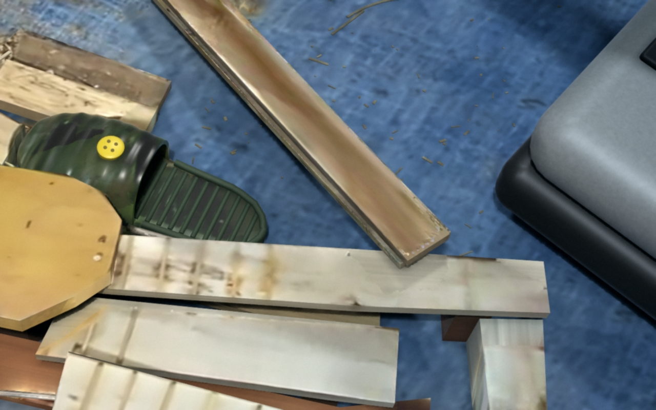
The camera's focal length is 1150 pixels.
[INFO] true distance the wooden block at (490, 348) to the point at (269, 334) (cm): 21.5
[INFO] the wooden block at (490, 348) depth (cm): 110.8
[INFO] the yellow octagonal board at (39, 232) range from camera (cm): 106.8
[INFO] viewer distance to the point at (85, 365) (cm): 102.8
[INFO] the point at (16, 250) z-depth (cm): 105.0
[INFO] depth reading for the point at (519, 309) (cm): 109.4
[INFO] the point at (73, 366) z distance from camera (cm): 102.6
